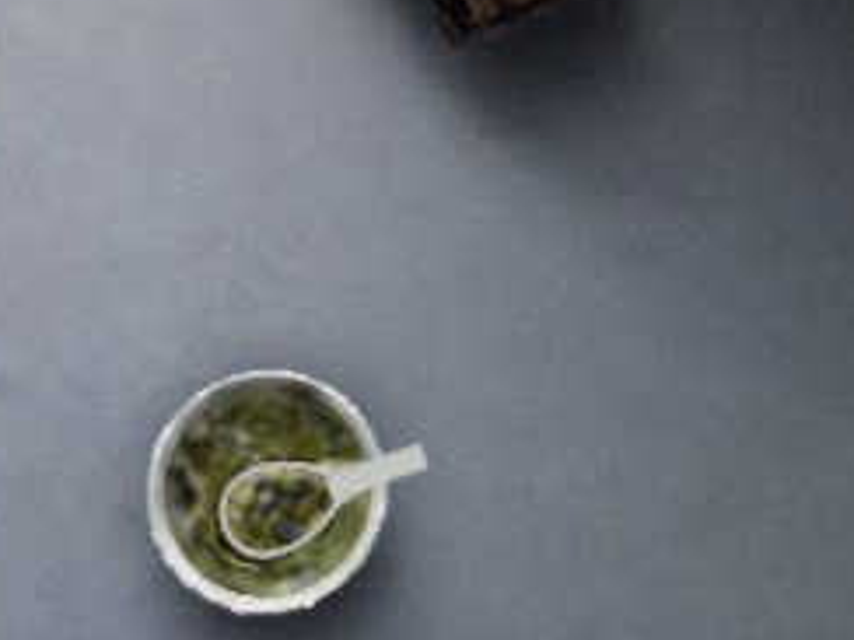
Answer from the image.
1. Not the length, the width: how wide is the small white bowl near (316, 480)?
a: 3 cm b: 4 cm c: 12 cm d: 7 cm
b: 4 cm
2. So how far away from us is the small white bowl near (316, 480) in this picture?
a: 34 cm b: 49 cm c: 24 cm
c: 24 cm
